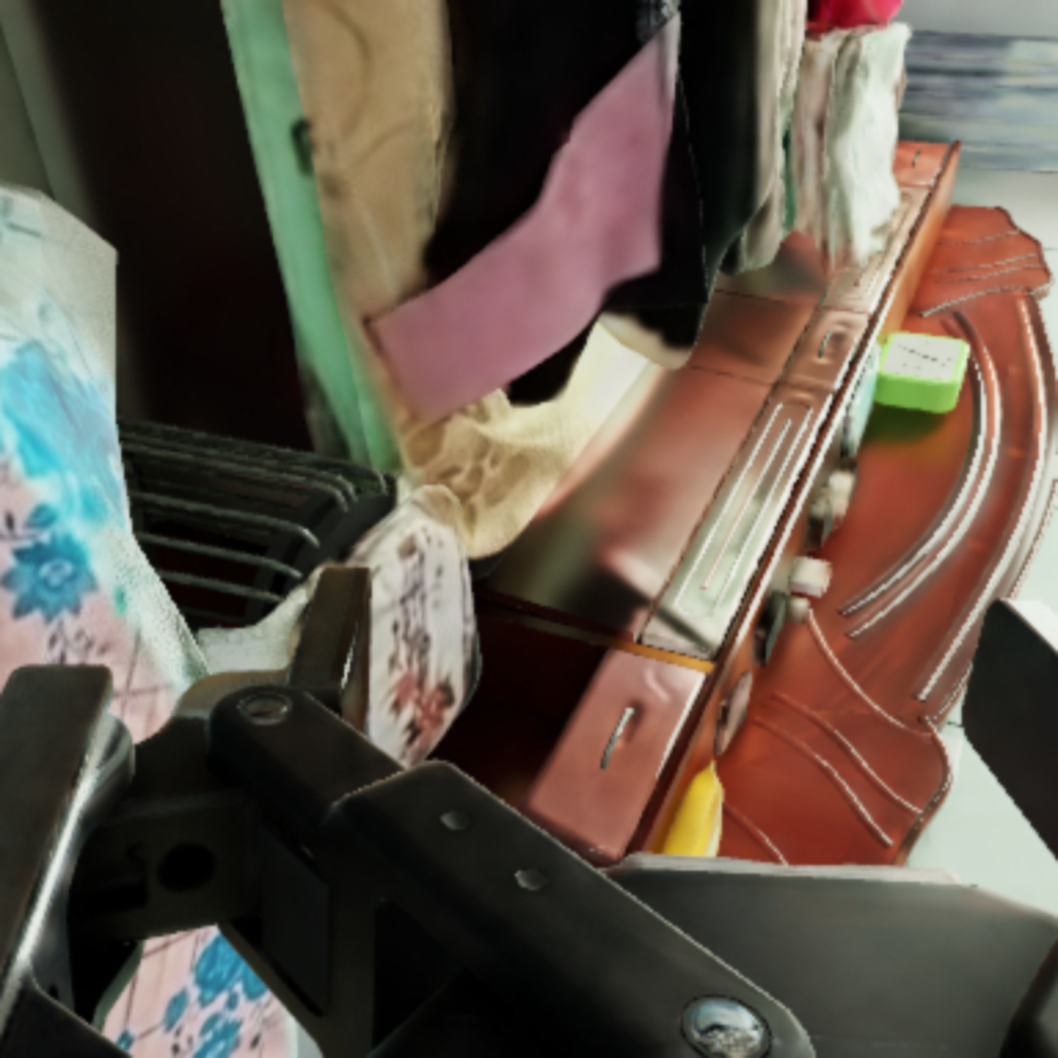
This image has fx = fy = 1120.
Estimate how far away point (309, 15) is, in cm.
92.1
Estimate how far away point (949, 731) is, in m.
1.31
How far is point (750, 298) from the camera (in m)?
1.86
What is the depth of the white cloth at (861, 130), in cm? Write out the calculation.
Actual size ≈ 33.2 cm
Endpoints: (850, 272), (869, 33)
Apparent size = sqrt((869 - 850)^2 + (272 - 33)^2) = 240 px
Depth = focal length * actual size / apparent size = 1120 * 33.2 / 240 = 154.9 cm
